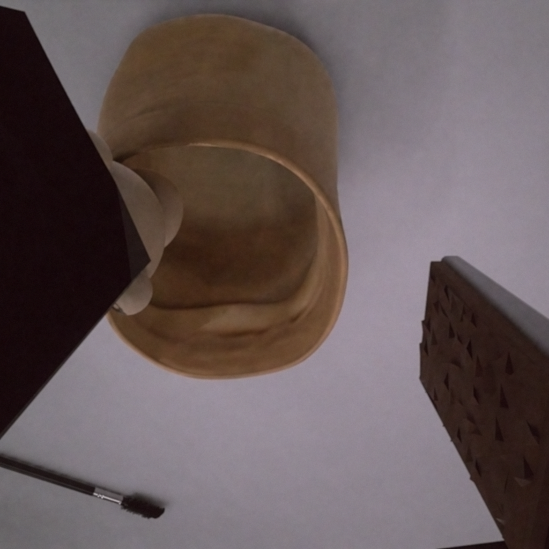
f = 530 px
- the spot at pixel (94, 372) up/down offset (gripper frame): down: 0.090 m
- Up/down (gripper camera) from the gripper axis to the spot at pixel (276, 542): down
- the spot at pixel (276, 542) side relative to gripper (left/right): right
